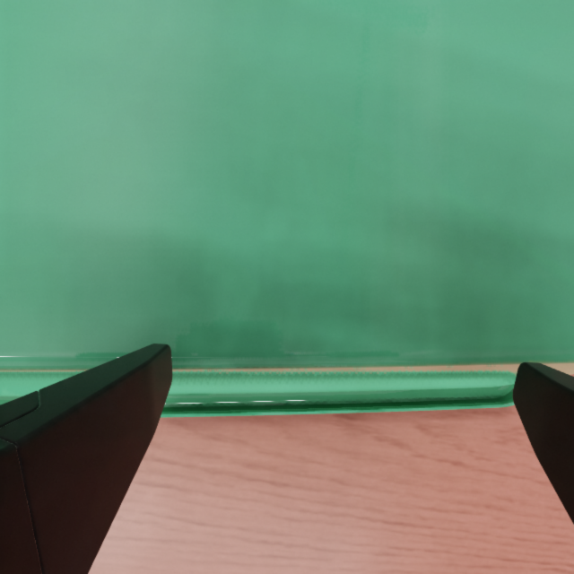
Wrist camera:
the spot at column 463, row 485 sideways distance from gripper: Right 90 millimetres.
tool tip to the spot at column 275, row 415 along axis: 130 millimetres.
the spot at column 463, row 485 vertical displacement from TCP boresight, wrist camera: Down 150 millimetres.
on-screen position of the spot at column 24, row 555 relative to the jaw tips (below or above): Below.
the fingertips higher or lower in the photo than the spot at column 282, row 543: Higher.
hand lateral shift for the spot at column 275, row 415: Left 27 millimetres.
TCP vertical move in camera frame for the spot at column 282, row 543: Down.
